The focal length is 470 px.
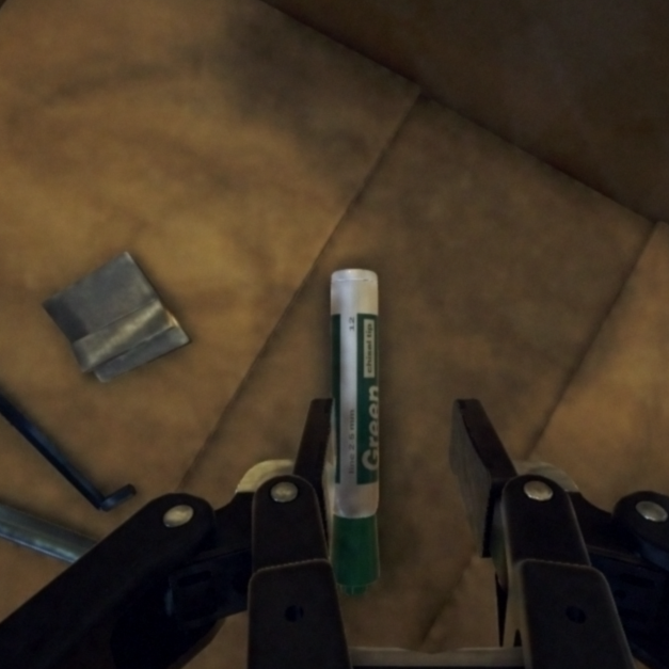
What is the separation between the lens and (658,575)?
0.076 m

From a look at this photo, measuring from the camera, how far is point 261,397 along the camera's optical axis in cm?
19.1

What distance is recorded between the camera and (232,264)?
0.192 m

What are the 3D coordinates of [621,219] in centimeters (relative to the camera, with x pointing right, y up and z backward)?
(12.0, 4.8, -19.2)

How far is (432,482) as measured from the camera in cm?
18.5

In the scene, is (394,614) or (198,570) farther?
(394,614)

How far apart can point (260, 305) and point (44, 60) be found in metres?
0.136

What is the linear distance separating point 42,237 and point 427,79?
0.167 m

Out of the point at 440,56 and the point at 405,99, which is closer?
the point at 440,56

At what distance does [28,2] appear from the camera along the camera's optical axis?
20.6 cm

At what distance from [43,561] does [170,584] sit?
0.138 metres

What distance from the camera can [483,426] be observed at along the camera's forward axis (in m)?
0.113

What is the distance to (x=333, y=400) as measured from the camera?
129mm

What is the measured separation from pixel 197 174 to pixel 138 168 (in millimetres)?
24

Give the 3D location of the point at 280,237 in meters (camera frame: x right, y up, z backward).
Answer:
(-0.022, 0.039, -0.192)

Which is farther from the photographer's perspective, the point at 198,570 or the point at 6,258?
the point at 6,258

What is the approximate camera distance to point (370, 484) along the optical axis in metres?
0.171

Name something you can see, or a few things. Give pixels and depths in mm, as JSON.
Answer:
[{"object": "hex key", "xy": [88, 491], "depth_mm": 181}, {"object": "metal bracket", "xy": [111, 321], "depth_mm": 188}, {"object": "marker", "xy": [363, 424], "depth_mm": 171}]
